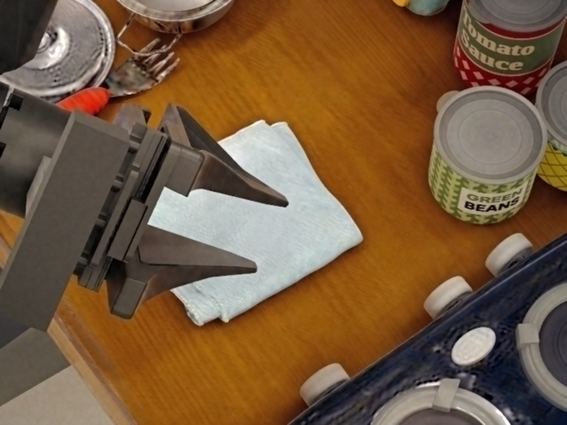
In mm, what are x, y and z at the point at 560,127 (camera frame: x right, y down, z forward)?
(159, -49, 838)

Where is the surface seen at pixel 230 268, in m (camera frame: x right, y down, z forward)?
(-0.027, 0.029, 0.755)

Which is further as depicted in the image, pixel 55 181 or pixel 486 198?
pixel 486 198

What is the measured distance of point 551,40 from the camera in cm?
85.8

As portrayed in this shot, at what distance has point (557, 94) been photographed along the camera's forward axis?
2.783 ft

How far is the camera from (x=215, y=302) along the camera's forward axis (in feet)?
2.72

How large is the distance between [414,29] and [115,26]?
0.19m

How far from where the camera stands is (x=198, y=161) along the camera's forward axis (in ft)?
2.17

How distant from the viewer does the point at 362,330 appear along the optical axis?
2.746 ft

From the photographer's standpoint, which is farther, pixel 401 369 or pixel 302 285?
pixel 302 285

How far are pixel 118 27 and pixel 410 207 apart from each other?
221 mm

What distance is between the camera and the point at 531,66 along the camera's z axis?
874 millimetres

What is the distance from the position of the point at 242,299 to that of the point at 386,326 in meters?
0.08

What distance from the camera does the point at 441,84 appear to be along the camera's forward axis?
0.91 metres

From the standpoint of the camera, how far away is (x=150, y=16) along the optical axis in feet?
2.93

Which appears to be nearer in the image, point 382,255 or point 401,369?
point 401,369

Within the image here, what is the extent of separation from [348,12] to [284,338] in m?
0.23
